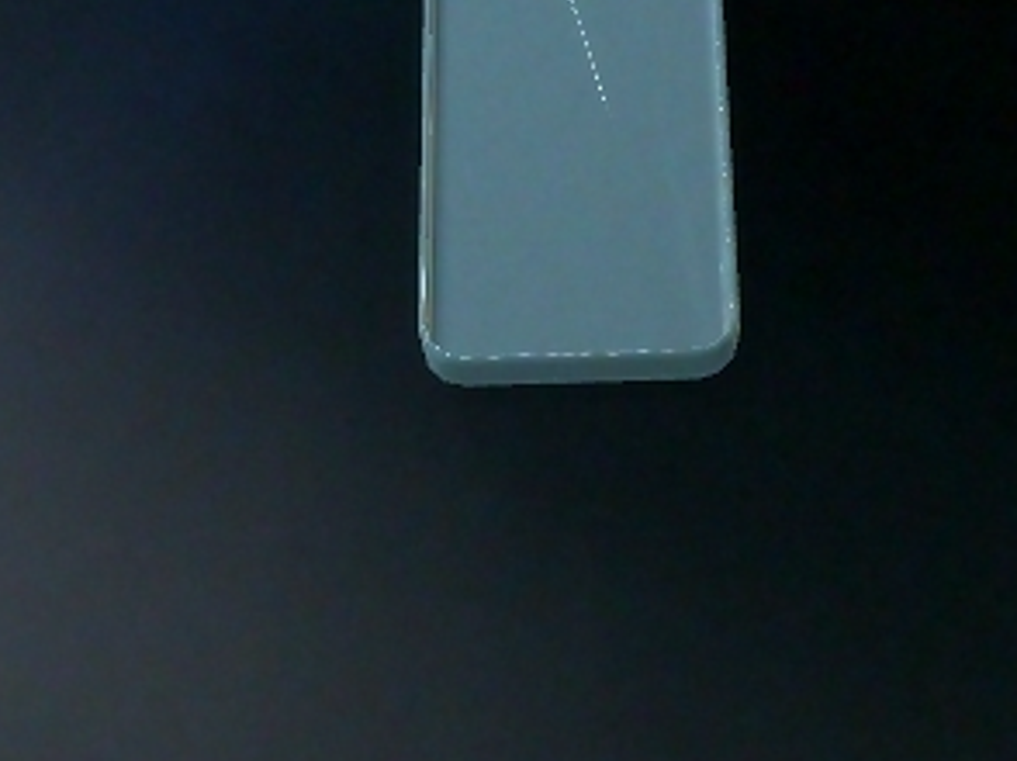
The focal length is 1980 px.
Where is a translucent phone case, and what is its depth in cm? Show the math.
Pixel: (607, 254)
Edge pixels: (422, 75), (725, 66)
Size in pixels = sqrt((725 - 422)**2 + (75 - 66)**2) = 303 px
True size ~ 5.9 cm
Depth = focal length * true size / size in pixels = 1980 * 5.9 / 303 = 38.6 cm
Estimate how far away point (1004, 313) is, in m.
0.383
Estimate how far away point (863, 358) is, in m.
0.377
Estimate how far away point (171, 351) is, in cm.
37.2
